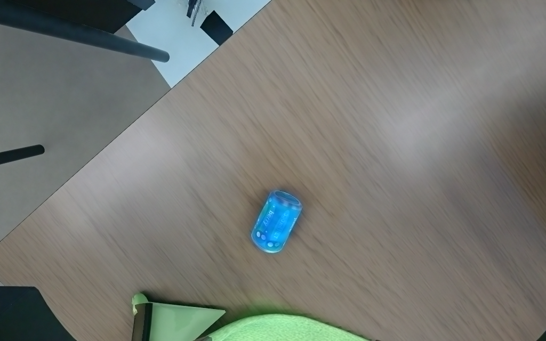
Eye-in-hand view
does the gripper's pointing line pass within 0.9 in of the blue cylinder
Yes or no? No
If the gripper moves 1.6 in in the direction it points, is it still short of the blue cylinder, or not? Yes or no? Yes
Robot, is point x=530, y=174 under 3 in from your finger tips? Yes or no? No
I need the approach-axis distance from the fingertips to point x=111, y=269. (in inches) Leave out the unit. 2.9
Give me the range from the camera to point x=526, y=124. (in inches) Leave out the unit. 7.3
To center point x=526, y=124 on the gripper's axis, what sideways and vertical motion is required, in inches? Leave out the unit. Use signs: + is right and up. 5.4, 3.4
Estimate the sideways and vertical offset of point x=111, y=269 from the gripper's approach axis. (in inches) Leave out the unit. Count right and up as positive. -5.1, -0.8
